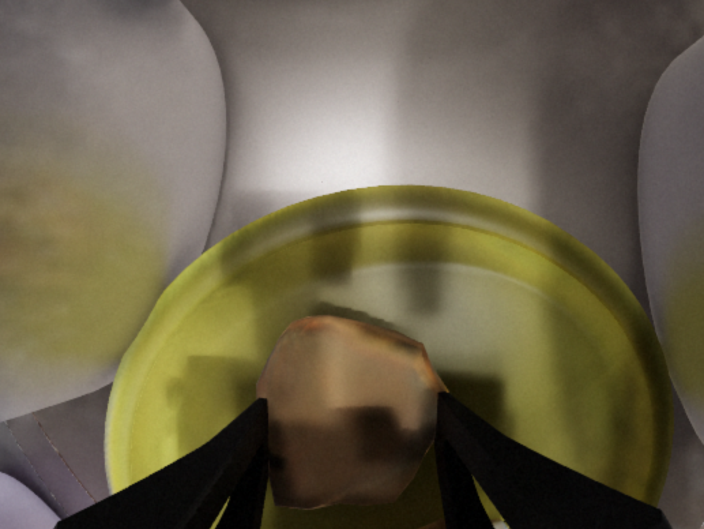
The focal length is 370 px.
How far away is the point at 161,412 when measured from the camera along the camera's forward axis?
5.43 inches

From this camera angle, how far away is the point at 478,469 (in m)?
0.07

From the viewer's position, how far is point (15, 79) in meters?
0.05

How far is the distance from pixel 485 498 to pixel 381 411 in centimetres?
7.8

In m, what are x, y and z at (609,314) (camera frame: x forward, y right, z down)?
(0.123, 0.102, 0.021)

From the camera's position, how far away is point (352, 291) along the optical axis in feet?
0.46

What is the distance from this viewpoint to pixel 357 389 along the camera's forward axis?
0.10m

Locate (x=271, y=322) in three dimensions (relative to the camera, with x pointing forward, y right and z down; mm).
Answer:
(141, -31, 22)

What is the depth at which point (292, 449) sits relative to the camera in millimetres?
99

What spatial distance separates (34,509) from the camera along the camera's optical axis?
0.463 ft

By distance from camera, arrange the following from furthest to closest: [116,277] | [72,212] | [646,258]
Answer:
[646,258] → [116,277] → [72,212]

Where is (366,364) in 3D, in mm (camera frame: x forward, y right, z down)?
(105, 4, 29)

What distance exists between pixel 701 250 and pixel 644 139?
65 millimetres

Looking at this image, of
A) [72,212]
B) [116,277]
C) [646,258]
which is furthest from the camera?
[646,258]

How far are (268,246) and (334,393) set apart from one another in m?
0.06

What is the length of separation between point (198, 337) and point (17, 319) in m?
0.08

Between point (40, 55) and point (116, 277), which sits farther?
point (116, 277)

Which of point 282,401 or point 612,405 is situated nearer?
point 282,401

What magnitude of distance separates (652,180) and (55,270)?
0.20m

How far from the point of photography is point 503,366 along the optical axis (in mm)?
133

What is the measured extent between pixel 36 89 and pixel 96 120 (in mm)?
21

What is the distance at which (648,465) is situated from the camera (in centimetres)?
11.5

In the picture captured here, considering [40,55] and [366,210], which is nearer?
[40,55]
